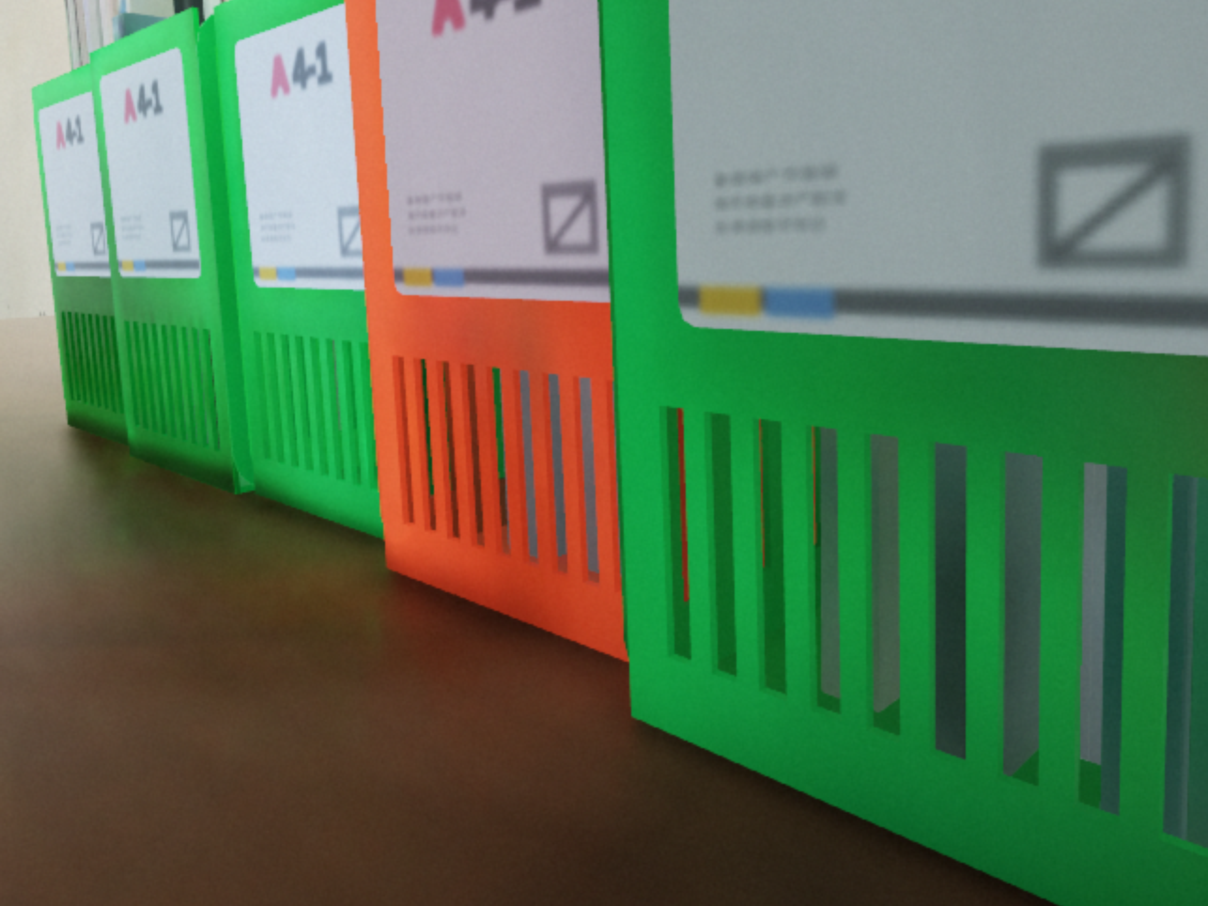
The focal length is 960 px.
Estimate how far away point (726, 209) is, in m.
0.128
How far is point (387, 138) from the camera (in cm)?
20.5
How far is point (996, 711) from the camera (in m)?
0.110
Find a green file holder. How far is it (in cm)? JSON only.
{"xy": [166, 200], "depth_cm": 30.8}
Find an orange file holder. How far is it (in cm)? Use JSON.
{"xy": [523, 156], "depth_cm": 17.6}
